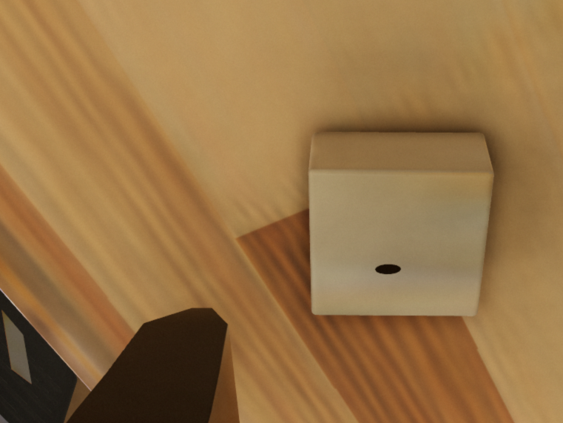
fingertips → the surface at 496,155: 0.05 m
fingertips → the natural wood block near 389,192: 0.03 m
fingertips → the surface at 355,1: 0.06 m
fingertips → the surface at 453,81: 0.05 m
